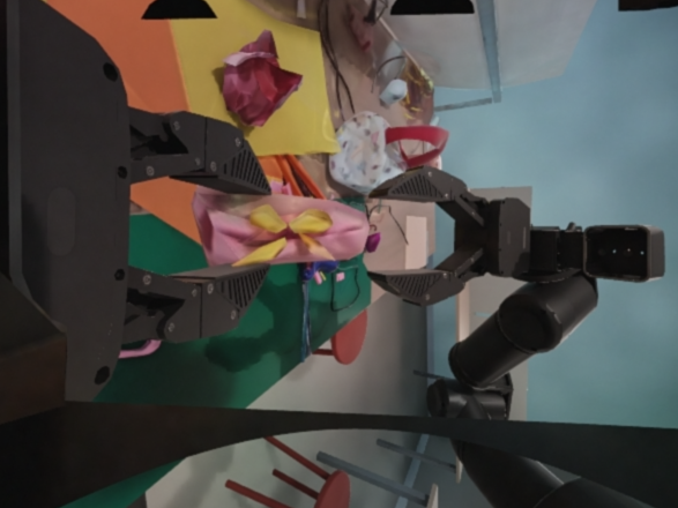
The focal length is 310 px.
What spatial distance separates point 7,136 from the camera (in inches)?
0.90

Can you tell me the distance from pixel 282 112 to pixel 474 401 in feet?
1.865

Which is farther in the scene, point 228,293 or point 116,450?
point 228,293

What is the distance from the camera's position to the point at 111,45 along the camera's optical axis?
10.80 inches

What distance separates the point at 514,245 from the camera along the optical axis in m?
0.303

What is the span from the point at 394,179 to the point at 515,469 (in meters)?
0.406

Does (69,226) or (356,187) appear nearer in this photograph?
(69,226)

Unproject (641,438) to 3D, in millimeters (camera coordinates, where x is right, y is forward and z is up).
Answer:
(13, 14, -8)

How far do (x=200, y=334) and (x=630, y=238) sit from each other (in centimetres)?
35.0

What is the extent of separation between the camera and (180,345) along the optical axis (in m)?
0.368

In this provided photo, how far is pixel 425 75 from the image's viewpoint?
1.151 meters

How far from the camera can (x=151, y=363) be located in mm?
341

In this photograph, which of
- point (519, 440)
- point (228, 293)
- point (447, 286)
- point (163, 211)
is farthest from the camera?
point (163, 211)

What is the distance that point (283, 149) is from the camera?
47.0 cm

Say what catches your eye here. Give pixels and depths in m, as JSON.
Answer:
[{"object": "crumpled pink paper", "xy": [255, 75], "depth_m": 0.380}, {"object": "white cardboard sheet", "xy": [418, 234], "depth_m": 1.232}, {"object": "pink angular block", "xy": [355, 19], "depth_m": 0.644}, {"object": "white basket", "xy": [380, 142], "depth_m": 0.570}, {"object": "pink bag", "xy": [229, 237], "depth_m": 0.198}]

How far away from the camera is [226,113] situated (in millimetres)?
382

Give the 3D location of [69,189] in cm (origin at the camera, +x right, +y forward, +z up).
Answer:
(-5.3, 6.3, 1.3)

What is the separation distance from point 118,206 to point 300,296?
0.495 metres
